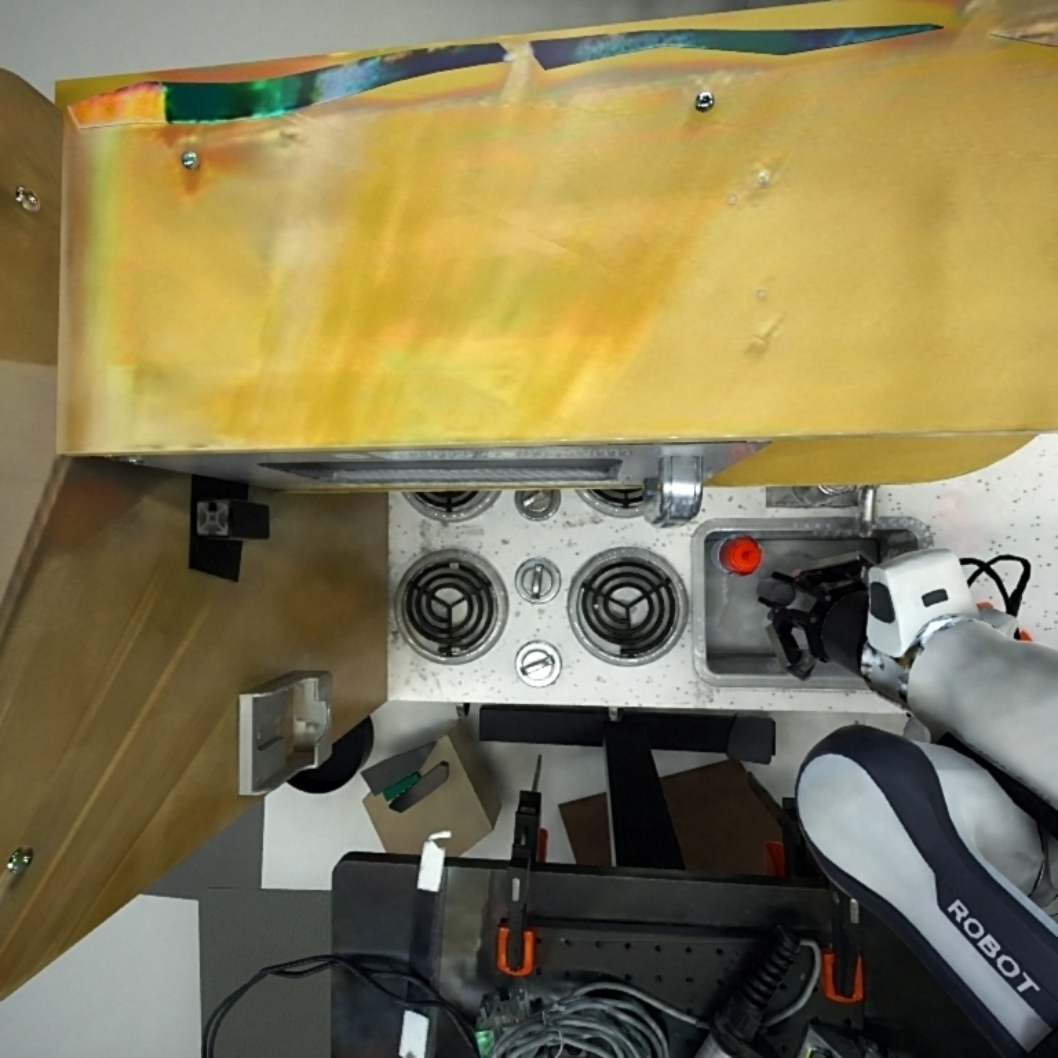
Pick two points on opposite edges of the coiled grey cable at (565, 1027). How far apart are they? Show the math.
Physical size ≈ 12.6 cm
Edges: (508, 1027), (659, 1027)
Apparent size = 659 - 508 = 151 px
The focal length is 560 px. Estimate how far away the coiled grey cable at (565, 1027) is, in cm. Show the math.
Distance = focal length * physical size / apparent size = 560 * 12.6 / 151 = 46.7 cm
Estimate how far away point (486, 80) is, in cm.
23.8
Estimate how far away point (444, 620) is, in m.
0.64
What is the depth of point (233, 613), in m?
0.38
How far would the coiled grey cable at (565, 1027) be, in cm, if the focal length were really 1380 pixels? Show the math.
Distance = focal length * physical size / apparent size = 1380 * 12.6 / 151 = 115.2 cm
